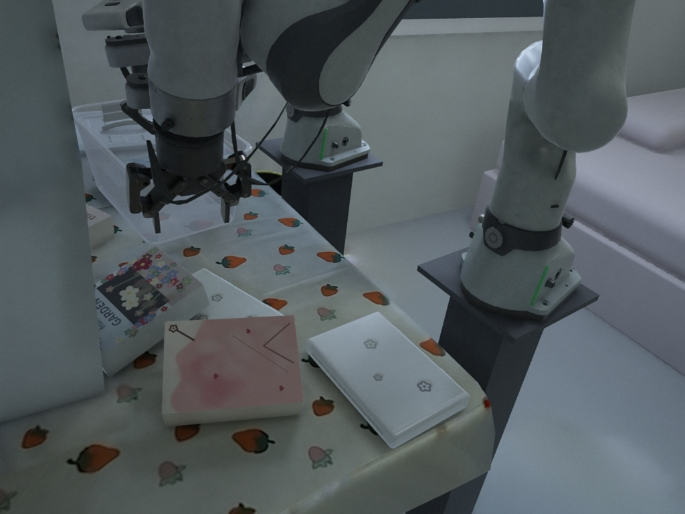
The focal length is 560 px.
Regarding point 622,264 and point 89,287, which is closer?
point 89,287

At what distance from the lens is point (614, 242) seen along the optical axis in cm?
201.7

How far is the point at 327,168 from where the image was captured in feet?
4.238

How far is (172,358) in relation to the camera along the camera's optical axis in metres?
0.682

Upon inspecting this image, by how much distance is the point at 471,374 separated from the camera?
1045 mm

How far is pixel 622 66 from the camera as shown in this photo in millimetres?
681

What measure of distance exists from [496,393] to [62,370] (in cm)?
75.4

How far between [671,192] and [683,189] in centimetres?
7.5

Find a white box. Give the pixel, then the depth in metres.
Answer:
[360, 347], 0.792 metres

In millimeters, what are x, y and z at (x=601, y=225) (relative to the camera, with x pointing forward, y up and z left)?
(2035, 114, -947)

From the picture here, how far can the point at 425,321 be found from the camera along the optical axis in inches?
78.77

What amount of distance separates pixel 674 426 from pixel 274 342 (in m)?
1.532

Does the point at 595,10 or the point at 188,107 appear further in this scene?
the point at 595,10

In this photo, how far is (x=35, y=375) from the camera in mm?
652

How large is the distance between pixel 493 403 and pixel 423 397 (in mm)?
417

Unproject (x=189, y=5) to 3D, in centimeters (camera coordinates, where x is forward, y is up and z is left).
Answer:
(47.1, 21.3, 12.9)

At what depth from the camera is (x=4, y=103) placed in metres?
0.494

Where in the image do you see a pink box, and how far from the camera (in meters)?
(247,354), 0.701 meters

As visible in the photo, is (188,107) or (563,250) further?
(563,250)
